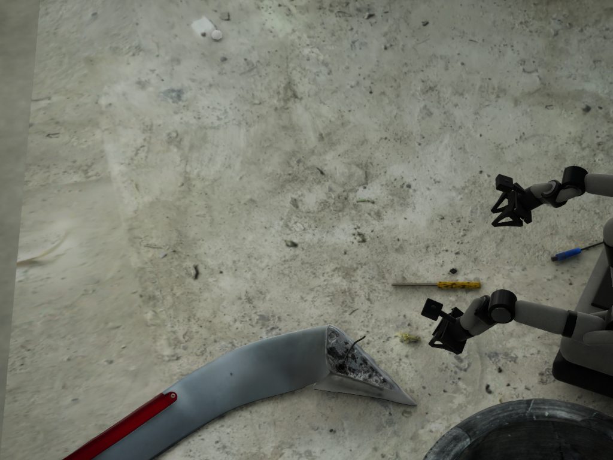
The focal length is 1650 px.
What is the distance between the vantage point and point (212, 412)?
4074 millimetres

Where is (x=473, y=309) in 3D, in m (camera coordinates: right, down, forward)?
(0.397, 0.190, 3.919)

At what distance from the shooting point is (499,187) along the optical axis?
4270 mm

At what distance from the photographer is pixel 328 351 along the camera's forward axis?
4069 mm

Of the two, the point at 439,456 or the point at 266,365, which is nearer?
the point at 439,456

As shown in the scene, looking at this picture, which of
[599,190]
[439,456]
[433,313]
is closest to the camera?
[439,456]

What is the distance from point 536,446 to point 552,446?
3.7cm

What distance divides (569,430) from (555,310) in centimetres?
28.1

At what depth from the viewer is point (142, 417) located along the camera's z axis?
158.56 inches

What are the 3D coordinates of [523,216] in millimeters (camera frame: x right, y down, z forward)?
(565, -35, 4303)

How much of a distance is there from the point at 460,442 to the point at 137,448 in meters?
0.814

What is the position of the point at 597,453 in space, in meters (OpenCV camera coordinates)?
(0.683, 0.525, 3.876)

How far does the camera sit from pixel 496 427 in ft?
12.208

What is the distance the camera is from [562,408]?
374.8cm

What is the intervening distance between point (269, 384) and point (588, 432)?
0.803m

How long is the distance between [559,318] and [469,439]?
1.243 ft

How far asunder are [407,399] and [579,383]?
0.422 m

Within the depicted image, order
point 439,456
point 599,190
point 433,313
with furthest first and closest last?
point 599,190, point 433,313, point 439,456

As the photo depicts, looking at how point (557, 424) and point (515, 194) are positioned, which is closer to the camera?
point (557, 424)

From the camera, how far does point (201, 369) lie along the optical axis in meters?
4.120

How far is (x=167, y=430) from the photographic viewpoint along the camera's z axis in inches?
158.73

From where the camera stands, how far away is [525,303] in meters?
3.863

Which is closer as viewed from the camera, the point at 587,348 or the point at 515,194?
the point at 587,348
